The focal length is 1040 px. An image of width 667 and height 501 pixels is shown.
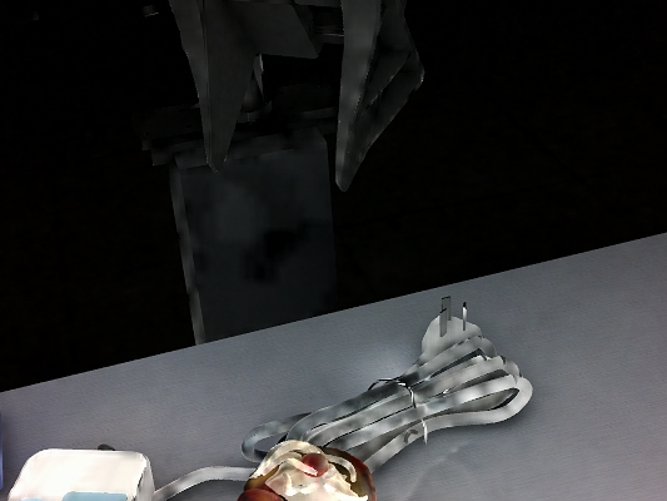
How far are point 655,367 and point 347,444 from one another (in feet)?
0.721

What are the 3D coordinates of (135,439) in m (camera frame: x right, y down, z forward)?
(-0.120, 0.114, 0.625)

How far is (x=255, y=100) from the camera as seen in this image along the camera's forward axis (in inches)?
38.39

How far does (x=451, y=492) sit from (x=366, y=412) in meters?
0.064

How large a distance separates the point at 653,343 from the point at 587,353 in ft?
0.146

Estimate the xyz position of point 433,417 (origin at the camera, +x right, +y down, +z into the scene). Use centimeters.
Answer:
(5.9, 9.9, 61.3)

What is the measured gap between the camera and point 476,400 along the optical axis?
0.624 m

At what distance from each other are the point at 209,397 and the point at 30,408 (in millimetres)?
114

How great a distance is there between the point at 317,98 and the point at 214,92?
1.515 ft

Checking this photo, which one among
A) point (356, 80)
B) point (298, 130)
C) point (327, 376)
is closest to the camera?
point (356, 80)

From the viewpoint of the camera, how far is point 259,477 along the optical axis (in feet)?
1.685

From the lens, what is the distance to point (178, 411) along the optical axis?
0.644 metres

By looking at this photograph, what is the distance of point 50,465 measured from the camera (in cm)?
56.1

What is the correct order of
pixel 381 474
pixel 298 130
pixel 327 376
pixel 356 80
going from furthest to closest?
pixel 298 130, pixel 327 376, pixel 381 474, pixel 356 80

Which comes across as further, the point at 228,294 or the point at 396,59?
the point at 228,294

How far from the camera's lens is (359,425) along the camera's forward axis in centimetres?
56.9

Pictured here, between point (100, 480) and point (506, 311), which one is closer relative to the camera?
point (100, 480)

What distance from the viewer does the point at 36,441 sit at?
628 mm

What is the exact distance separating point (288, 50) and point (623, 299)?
0.978 ft

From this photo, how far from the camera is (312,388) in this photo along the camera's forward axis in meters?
0.655

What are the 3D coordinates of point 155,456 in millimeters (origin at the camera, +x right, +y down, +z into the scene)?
(-105, 121, 610)

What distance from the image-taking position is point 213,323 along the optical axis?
1.032 metres

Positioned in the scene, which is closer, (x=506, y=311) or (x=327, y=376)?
(x=327, y=376)
